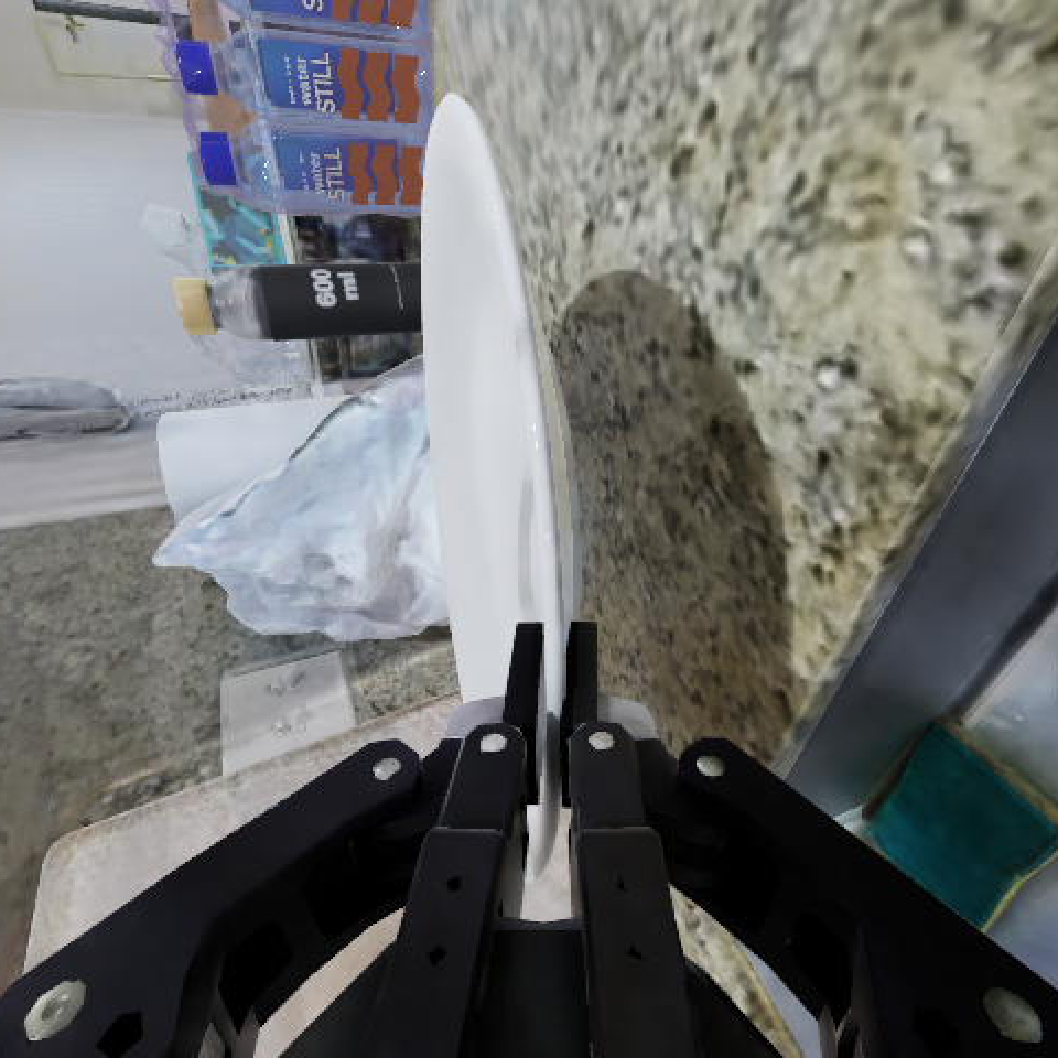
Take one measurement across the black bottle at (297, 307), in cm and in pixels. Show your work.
Real span: about 6.6 cm
Endpoints: (296, 264), (298, 338)
Span in the image = sqrt((298 - 296)^2 + (338 - 264)^2) = 74 px
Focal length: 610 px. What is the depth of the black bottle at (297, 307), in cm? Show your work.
Distance from the camera = focal length * real span / span in the image = 610 * 6.6 / 74 = 54.4 cm
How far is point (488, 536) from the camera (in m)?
0.30
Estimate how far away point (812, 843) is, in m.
0.09
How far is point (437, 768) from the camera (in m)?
0.11
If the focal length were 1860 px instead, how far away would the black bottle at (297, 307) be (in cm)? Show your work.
Distance from the camera = focal length * real span / span in the image = 1860 * 6.6 / 74 = 165.9 cm
